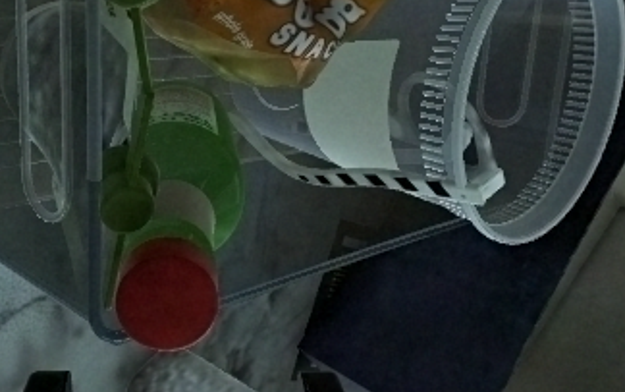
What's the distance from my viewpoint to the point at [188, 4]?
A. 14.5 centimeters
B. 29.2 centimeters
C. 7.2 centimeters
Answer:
B.
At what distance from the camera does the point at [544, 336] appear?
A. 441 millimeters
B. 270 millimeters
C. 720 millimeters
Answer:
C.
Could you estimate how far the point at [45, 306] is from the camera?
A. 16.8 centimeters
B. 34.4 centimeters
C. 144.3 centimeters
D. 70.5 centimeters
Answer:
B.
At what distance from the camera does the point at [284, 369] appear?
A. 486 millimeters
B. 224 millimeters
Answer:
A.
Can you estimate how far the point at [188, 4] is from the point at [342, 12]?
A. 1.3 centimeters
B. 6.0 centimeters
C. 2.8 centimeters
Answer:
B.
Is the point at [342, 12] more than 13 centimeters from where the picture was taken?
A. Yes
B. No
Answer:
A.
